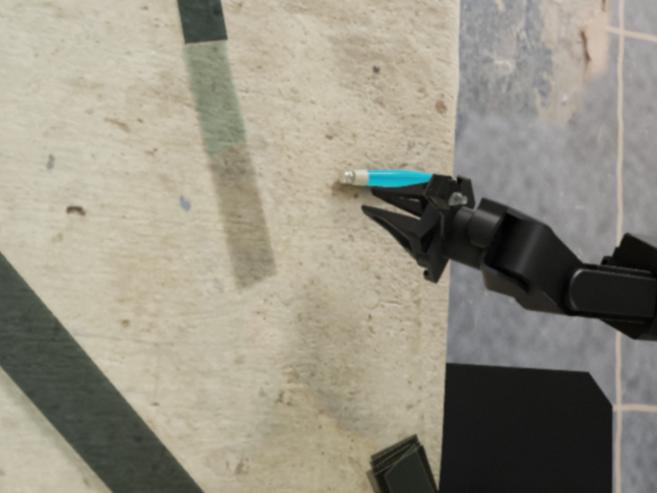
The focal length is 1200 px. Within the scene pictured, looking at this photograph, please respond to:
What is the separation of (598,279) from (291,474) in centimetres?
38.4

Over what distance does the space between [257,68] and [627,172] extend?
5.182 feet

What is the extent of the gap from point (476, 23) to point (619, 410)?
899 mm

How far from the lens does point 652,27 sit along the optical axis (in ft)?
9.12

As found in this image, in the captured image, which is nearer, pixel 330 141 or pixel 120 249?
pixel 120 249

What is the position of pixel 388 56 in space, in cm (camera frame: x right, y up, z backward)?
(7.0, 22.2, -139.4)

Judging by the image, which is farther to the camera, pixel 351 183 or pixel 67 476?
pixel 351 183

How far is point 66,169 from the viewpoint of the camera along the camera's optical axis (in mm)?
1190

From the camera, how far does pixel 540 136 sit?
2575mm

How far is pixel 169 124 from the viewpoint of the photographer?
124.9 centimetres

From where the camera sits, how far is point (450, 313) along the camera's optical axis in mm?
2411

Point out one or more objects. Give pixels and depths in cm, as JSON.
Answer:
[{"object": "long dark flat strip", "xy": [78, 405], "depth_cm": 117.0}]

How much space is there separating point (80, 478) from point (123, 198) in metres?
0.28

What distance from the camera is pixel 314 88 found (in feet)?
4.40

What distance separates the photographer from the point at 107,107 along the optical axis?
1.22 m

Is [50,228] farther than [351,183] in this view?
No

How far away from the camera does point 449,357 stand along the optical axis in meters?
2.40

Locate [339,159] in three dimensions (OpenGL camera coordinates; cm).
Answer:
(1.3, 9.9, -134.8)
